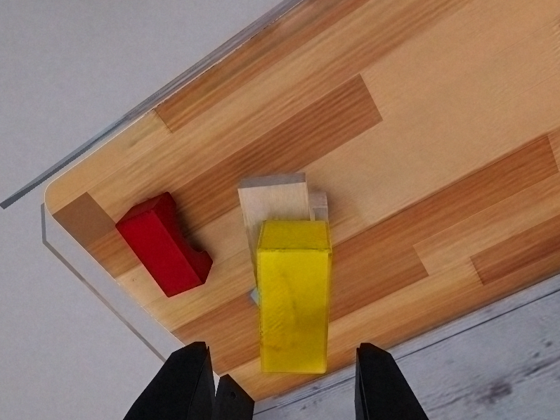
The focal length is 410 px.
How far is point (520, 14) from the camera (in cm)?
22.5
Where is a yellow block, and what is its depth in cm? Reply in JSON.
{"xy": [289, 271], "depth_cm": 15.6}
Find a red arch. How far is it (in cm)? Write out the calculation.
Pixel: (161, 233)
Opposite edges: (138, 204), (192, 288)
Span in pixels = sqrt((192 - 138)**2 + (288 - 204)**2) = 100 px
Actual span ~ 6.5 cm
Distance from the camera = focal length * actual span / span in pixels = 410 * 6.5 / 100 = 26.6 cm
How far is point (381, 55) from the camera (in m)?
0.235
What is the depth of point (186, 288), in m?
0.275
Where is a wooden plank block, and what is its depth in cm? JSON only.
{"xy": [264, 195], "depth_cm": 17.3}
